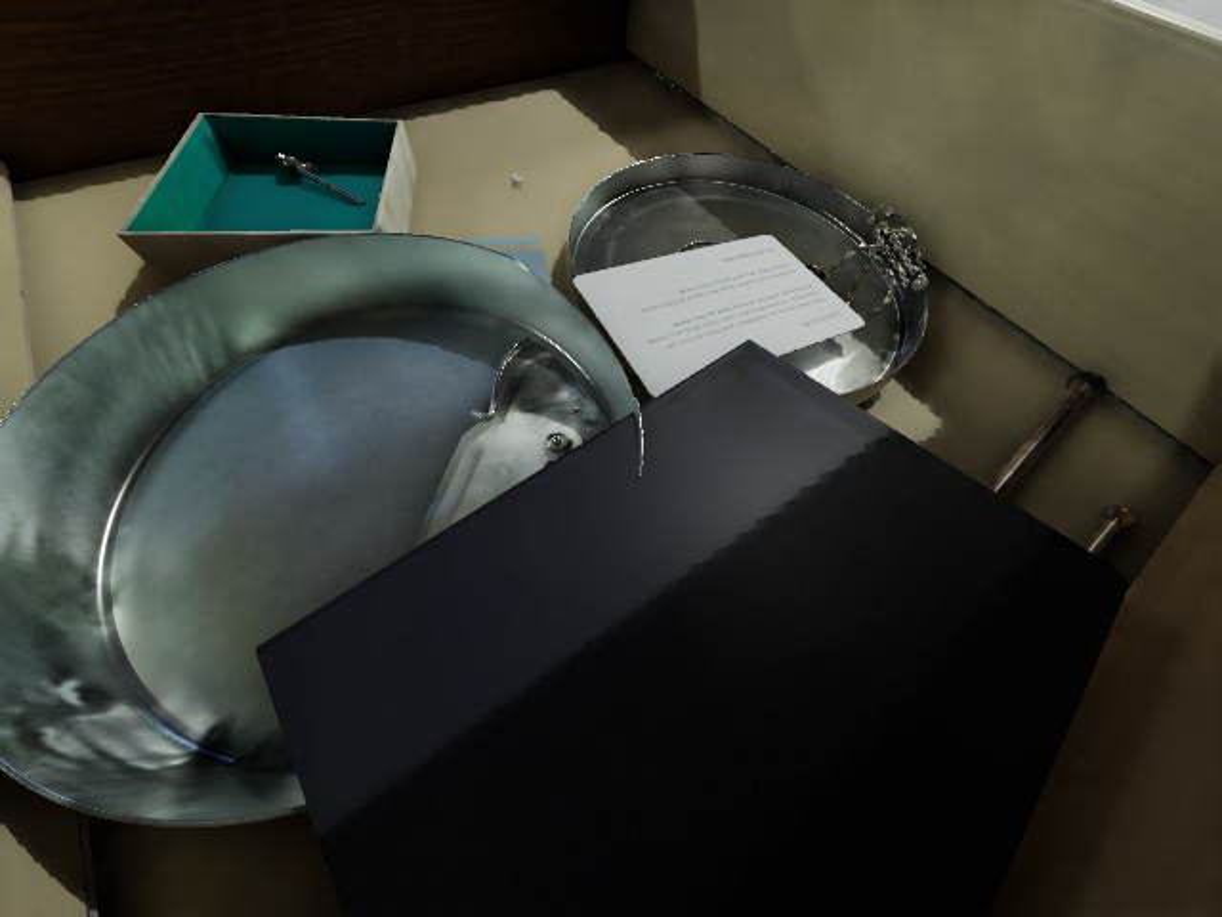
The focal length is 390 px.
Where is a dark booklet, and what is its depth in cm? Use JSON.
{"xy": [886, 761], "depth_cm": 5.7}
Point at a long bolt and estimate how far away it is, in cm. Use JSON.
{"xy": [1116, 512], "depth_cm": 11.3}
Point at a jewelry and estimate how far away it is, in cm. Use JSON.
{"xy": [915, 285], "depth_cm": 13.7}
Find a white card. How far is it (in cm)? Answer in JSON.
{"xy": [644, 319], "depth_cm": 12.0}
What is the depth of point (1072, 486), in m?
0.122
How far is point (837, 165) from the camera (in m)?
0.169
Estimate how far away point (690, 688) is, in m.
0.061
